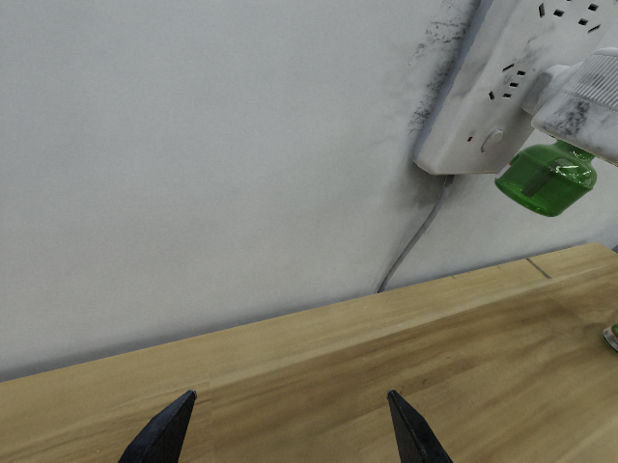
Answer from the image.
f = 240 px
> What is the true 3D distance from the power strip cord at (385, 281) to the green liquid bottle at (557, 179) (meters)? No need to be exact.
Close to 0.21 meters.
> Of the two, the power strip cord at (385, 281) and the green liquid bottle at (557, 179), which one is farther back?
I think the power strip cord.
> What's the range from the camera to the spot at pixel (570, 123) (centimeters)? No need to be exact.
Roughly 13 centimeters.
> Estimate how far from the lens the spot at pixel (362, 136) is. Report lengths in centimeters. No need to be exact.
About 18 centimeters from the camera.
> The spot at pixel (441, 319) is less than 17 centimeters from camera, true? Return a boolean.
False
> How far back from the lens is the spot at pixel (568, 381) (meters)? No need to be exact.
Approximately 0.27 meters.
